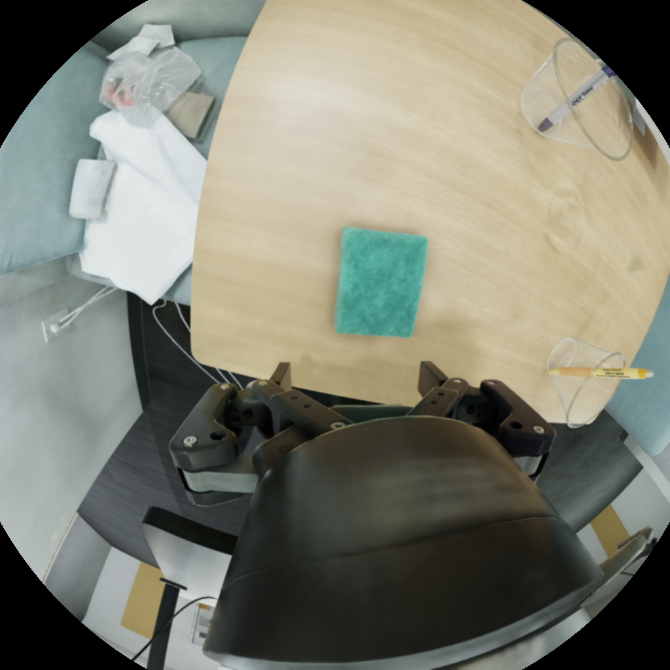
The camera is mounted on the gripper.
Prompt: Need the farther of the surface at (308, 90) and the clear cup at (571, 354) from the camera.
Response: clear cup at (571, 354)

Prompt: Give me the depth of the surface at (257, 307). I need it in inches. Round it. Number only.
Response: 8

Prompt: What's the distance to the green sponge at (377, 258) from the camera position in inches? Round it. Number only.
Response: 7

